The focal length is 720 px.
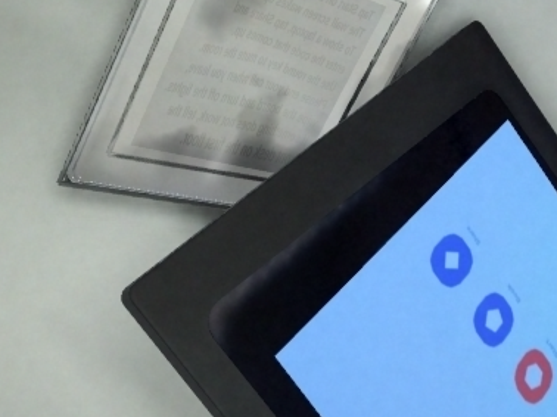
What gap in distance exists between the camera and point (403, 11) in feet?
1.03

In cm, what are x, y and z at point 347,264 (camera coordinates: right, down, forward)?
(2.5, 2.0, 25.5)

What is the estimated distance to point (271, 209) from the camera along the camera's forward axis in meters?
0.25

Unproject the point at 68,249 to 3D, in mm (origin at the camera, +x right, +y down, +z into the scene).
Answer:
(-93, 18, 330)

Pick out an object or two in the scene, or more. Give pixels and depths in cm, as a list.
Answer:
- clear flat square [291, 11]: 31.1 cm

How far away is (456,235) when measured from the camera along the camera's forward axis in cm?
28.0

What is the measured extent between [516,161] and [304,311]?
0.414ft

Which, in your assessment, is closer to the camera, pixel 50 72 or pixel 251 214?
pixel 251 214

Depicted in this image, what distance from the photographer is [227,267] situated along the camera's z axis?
0.23 m

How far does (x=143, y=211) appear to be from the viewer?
0.33 m

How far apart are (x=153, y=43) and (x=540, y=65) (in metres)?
0.18

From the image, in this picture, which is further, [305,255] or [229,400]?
[305,255]

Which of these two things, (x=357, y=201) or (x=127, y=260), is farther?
(x=127, y=260)

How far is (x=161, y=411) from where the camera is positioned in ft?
1.11

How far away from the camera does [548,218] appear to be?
306mm

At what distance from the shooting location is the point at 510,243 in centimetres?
29.2

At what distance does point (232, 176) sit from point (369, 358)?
10.6cm

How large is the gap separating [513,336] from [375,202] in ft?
0.27
